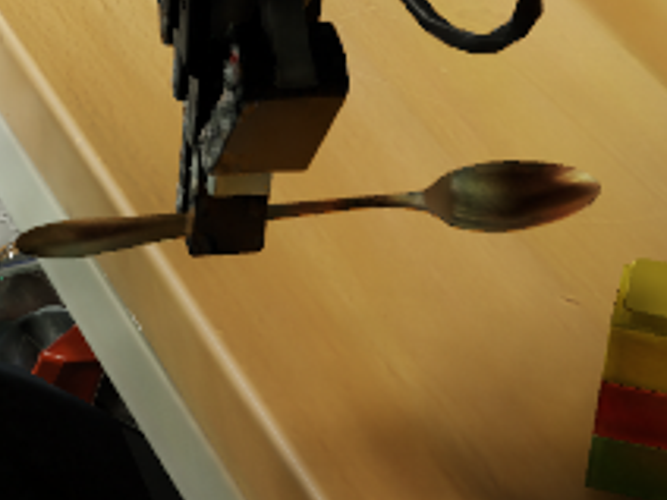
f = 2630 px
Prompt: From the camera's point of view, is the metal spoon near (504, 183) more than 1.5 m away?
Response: No.

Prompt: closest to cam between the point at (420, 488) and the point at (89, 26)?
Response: The point at (420, 488).

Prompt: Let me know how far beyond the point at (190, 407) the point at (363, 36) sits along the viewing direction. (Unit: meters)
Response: Around 0.133 m.

